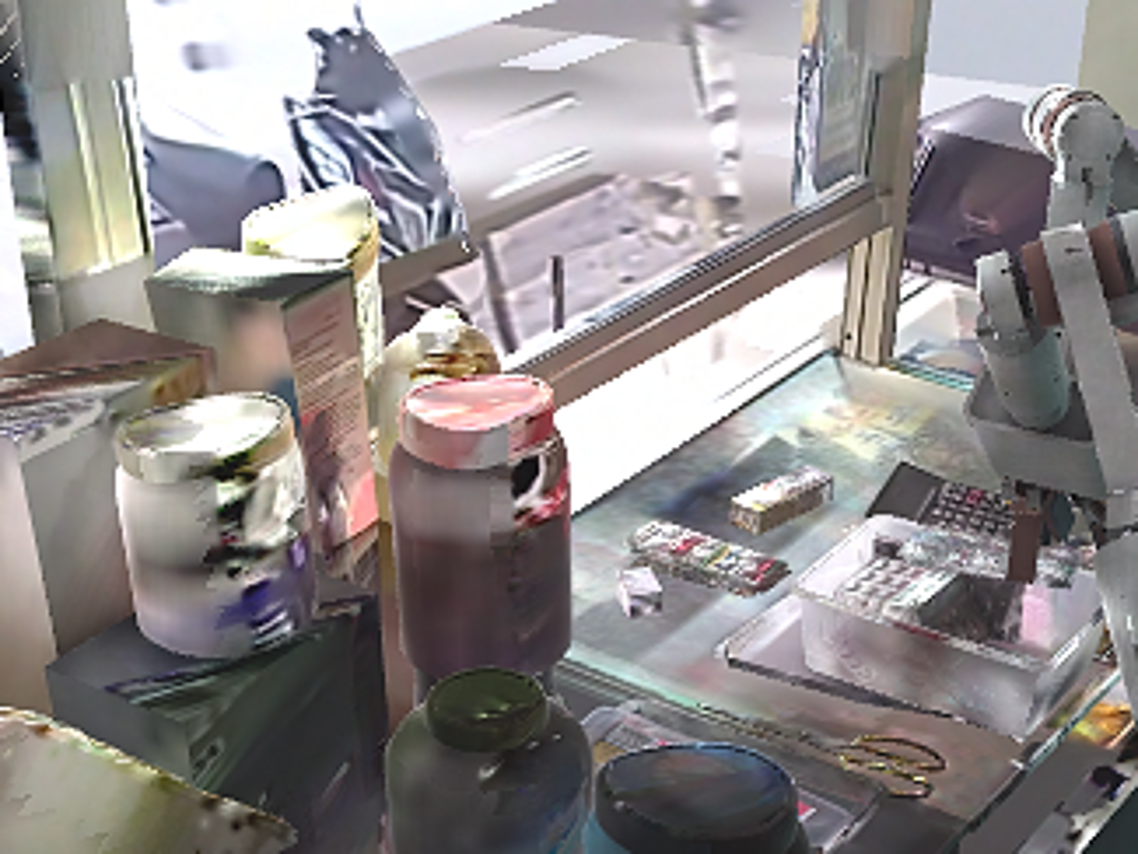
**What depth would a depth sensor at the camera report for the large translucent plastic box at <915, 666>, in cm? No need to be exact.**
140

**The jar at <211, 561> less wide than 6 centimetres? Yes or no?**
no

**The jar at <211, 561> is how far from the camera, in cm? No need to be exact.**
98

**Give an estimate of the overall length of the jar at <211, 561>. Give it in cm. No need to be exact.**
15

